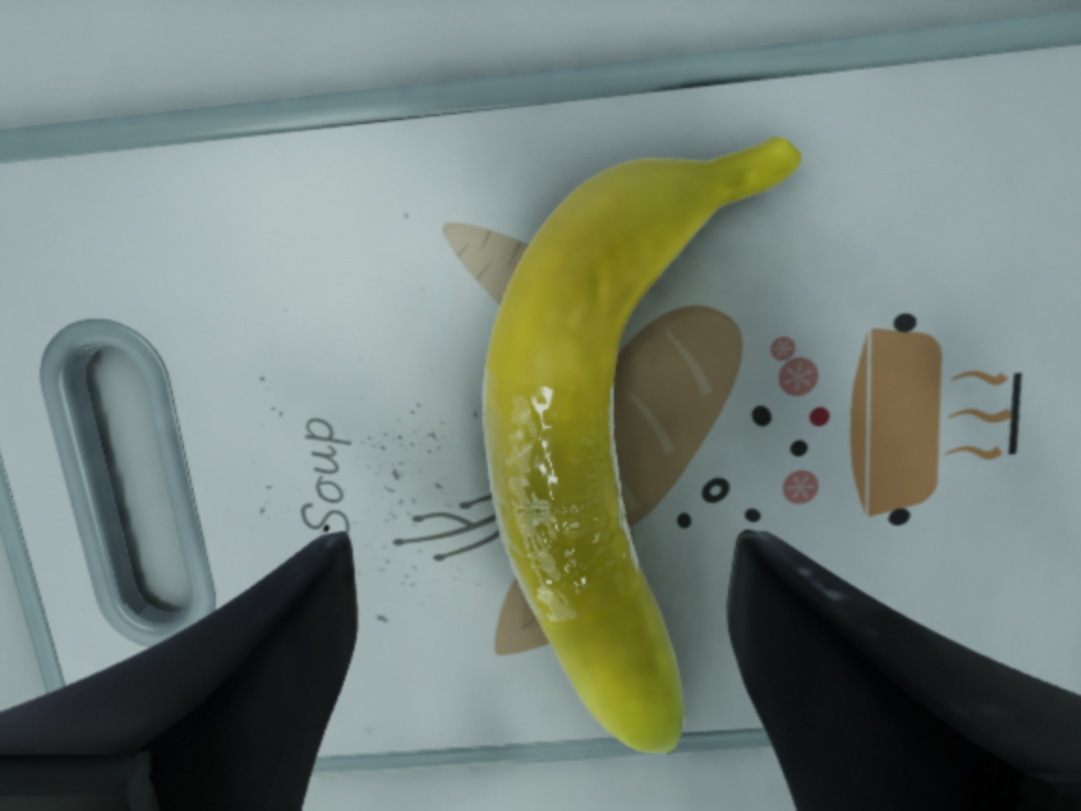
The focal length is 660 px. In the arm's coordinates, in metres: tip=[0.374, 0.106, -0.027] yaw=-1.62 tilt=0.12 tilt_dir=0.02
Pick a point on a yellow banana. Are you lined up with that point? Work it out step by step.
Yellow banana: pixel (552, 425)
Where the gripper would land: (521, 485)
Offset right in the picture ≈ 0.008 m
Offset up in the picture ≈ 0.016 m
Picture right, in the arm's axes = (cos(yaw), sin(yaw)) = (cos(-1.62), sin(-1.62)) = (-0.049, -0.999)
Picture up, in the arm's axes = (-sin(yaw), cos(yaw)) = (0.999, -0.049)
Move = offset right × picture right + offset up × picture up = 0.008 × (-0.049, -0.999) + 0.016 × (0.999, -0.049) = (0.016, -0.009) m
Target = tip + move = (0.374, 0.106) + (0.016, -0.009) = (0.390, 0.097) m
Distance to move = √(0.016² + (-0.009)²) = 0.018 m
Lined up (within 0.02 m)? 0.018 < 0.02, so yes
